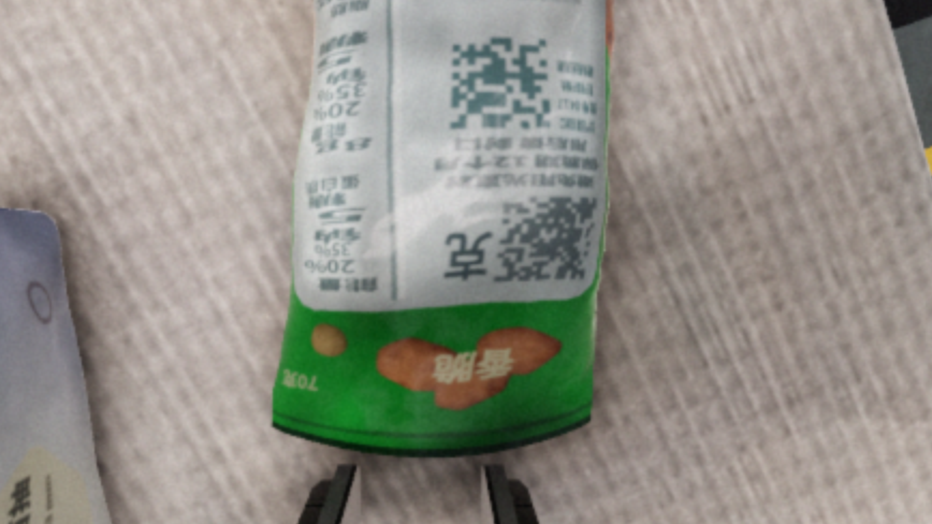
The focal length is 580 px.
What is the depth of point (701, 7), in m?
0.18
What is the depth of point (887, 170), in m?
0.19
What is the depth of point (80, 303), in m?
0.19
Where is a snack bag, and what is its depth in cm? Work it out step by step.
Position in the image: (486, 325)
Edges: (305, 112), (609, 116)
Apparent size = √((609 - 305)² + (116 - 112)²) = 304 px
Actual size ≈ 8.4 cm
Distance = focal length · actual size / apparent size = 580 · 8.4 / 304 = 16.0 cm
